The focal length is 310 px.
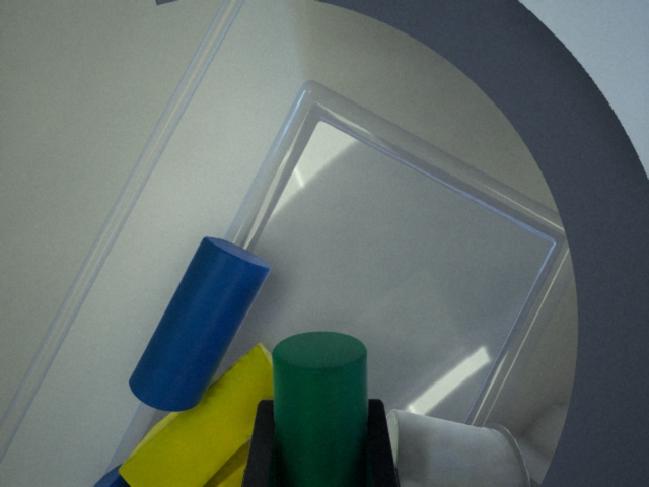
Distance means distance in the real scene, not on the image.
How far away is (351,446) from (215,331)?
2.34 inches

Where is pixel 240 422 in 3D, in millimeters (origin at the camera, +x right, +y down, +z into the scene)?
(-35, 76, 129)

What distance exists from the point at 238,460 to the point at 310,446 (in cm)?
6.4

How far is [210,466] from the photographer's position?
122mm

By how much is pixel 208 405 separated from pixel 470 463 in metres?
0.103

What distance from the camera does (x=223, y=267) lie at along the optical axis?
0.356ft

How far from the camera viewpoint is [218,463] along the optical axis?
123mm

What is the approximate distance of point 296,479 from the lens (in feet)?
0.287

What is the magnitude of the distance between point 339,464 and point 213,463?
6.6cm

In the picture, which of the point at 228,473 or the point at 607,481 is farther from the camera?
the point at 228,473

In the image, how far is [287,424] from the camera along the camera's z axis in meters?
0.088

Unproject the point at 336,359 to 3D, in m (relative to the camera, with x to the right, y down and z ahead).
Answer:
(0.003, 0.034, 0.089)

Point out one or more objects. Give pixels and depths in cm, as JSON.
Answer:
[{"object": "green block", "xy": [326, 393], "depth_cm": 8.4}, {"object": "blue cylinder", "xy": [201, 300], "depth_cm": 10.9}]

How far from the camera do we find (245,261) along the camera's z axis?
0.111 metres

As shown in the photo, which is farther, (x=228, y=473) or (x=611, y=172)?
(x=228, y=473)

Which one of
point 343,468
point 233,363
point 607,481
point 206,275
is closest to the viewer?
point 607,481

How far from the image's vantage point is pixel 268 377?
0.448 ft

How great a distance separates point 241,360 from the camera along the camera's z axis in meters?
0.134
